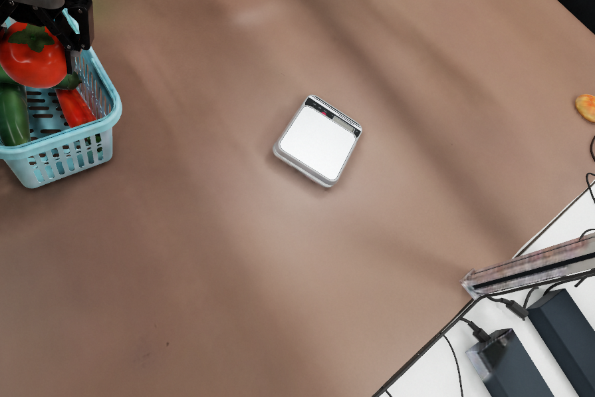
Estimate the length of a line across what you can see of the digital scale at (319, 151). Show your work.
Physical span ≈ 14.5 cm
Edges: (289, 121), (348, 160)
Span in pixels = √((348 − 289)² + (160 − 121)²) = 71 px
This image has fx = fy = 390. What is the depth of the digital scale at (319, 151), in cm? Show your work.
Distance = focal length × physical span / span in pixels = 390 × 14.5 / 71 = 79.6 cm
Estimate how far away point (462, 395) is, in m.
0.700
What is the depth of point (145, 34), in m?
0.859
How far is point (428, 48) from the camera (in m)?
1.108
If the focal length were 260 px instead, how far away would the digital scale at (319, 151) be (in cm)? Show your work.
Distance = focal length × physical span / span in pixels = 260 × 14.5 / 71 = 53.1 cm
